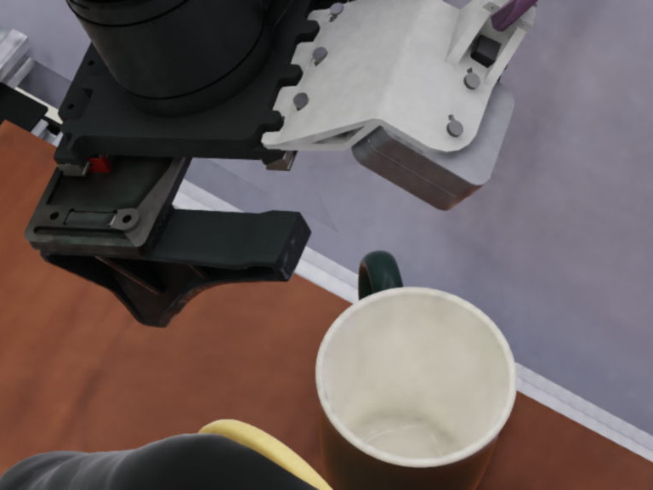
The dark green cup at (383, 425) and the surface at (281, 318) are 7.9 cm apart.
The surface at (53, 445) and the surface at (92, 37) are 34.7 cm apart.
The camera depth at the dark green cup at (383, 425) is 99.7 cm.
Relative to the camera, the surface at (167, 470) sits at a depth of 54.0 cm.
